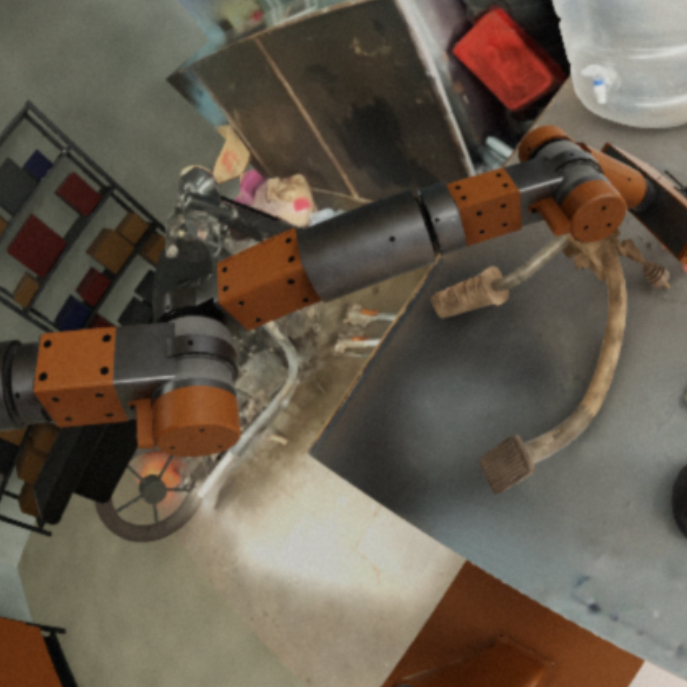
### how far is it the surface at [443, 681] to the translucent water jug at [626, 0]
About 976mm.

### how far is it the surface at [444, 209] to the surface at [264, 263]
About 129mm.

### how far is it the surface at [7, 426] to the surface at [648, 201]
About 564mm.

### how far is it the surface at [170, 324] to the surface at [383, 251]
About 157mm.

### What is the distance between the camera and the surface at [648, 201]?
About 340mm.

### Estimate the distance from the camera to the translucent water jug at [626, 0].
About 395mm.

